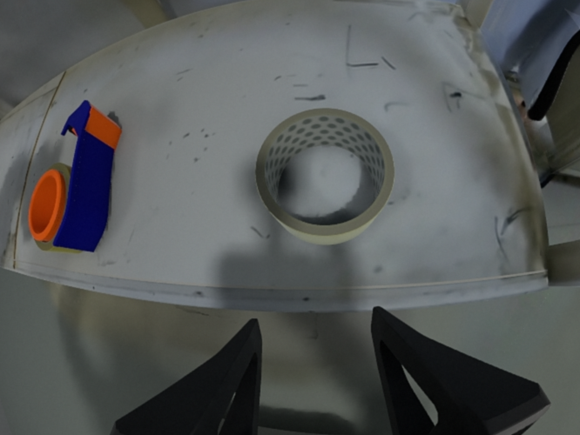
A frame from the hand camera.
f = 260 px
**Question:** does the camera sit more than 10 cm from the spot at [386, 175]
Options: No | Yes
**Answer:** Yes

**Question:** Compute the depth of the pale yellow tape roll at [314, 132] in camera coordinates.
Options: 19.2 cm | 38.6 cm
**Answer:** 19.2 cm

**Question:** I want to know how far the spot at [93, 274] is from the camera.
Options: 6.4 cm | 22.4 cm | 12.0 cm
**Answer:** 22.4 cm

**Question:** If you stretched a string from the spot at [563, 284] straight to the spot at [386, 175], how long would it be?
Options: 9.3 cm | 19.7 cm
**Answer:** 19.7 cm

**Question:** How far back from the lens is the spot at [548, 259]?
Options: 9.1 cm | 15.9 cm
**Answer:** 15.9 cm

